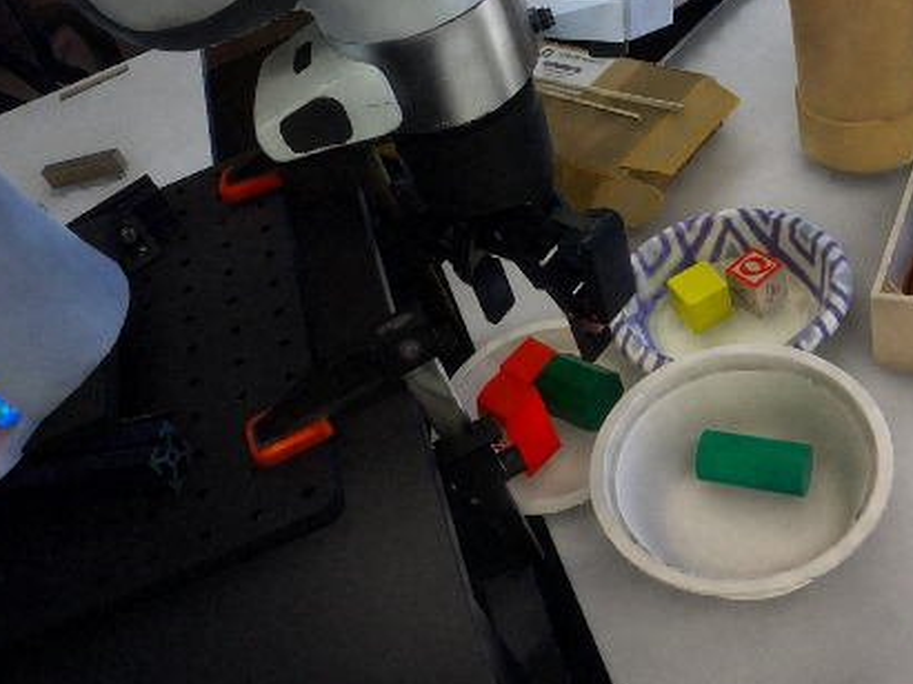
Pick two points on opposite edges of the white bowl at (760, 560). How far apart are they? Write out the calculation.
Actual span ≈ 15.4 cm
Edges: (589, 470), (895, 470)
Span in pixels = 895 - 589 = 306 px
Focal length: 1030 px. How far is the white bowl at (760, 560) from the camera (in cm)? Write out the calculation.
Distance from the camera = focal length × actual span / span in pixels = 1030 × 15.4 / 306 = 51.8 cm
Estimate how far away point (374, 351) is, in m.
0.470
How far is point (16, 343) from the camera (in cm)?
48.1
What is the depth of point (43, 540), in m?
0.489
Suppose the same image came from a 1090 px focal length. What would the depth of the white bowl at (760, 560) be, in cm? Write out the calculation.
Distance from the camera = focal length × actual span / span in pixels = 1090 × 15.4 / 306 = 54.9 cm
